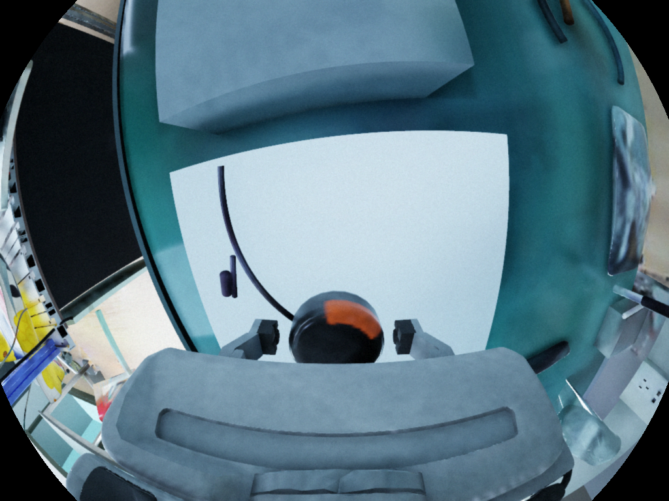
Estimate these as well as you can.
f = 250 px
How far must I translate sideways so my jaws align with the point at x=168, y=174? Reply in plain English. It's 11.4 cm left.
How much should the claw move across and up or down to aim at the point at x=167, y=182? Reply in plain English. Approximately 11.6 cm left and 9.9 cm up.
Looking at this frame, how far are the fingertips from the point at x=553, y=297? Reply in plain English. 21.7 cm away.
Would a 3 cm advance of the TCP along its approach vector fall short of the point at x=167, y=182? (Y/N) N
